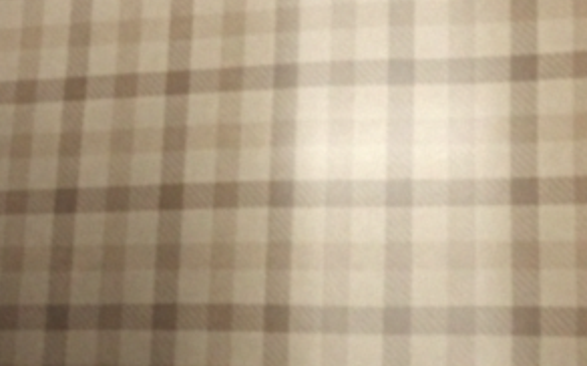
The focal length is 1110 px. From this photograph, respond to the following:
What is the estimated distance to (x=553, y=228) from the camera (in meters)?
0.115

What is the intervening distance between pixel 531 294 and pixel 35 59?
0.221 ft

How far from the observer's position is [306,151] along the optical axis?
125mm

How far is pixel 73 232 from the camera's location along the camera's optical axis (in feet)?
0.434

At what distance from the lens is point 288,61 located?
0.128 m

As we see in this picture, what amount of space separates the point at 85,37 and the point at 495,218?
0.182ft

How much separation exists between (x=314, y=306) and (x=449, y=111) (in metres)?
0.026

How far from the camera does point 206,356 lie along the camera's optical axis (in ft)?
0.406

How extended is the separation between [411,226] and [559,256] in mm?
16

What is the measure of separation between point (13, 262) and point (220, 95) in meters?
0.032

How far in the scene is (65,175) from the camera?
0.440ft

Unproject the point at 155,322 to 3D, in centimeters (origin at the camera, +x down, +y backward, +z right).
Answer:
(1.6, -12.7, -1.6)

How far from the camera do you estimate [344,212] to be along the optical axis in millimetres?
122

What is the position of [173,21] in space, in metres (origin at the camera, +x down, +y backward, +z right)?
(-0.019, -0.134, -0.014)

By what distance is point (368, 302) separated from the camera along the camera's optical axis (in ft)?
0.392

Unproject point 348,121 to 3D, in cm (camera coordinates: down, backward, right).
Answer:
(-0.7, -12.5, 0.6)

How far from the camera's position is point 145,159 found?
0.131 m
